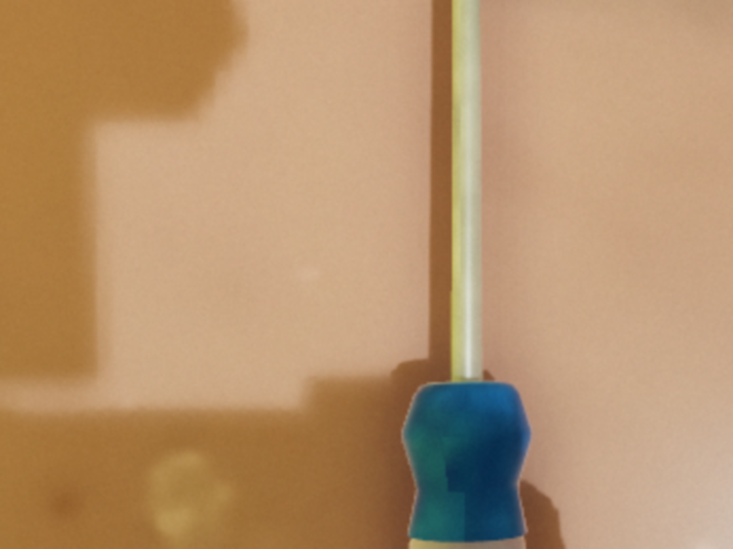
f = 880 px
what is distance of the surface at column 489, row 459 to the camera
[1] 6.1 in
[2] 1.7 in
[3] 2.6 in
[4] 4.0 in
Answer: [4] 4.0 in
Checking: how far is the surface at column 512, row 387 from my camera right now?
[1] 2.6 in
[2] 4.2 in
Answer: [2] 4.2 in
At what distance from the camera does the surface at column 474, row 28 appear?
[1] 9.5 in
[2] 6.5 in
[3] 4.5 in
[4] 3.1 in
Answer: [3] 4.5 in
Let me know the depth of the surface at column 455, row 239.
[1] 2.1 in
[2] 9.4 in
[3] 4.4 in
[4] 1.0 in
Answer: [3] 4.4 in
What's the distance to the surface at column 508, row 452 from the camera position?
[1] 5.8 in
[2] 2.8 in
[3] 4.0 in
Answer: [3] 4.0 in
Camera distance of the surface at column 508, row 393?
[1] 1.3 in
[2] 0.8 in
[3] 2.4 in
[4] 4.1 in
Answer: [4] 4.1 in
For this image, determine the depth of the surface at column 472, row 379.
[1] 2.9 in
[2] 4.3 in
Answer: [2] 4.3 in
